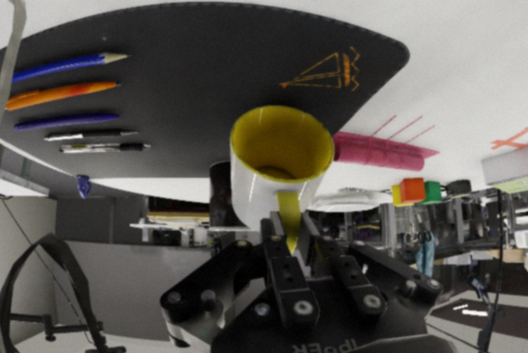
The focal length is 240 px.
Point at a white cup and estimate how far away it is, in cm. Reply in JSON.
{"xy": [265, 162], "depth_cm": 26.4}
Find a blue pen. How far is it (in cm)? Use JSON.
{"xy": [36, 122], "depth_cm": 16.2}
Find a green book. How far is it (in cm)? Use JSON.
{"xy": [519, 169], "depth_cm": 21.9}
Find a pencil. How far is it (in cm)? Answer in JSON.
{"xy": [34, 70], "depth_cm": 9.8}
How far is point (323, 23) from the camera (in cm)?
10.4
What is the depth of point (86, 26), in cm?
8.7
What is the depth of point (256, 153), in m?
0.245
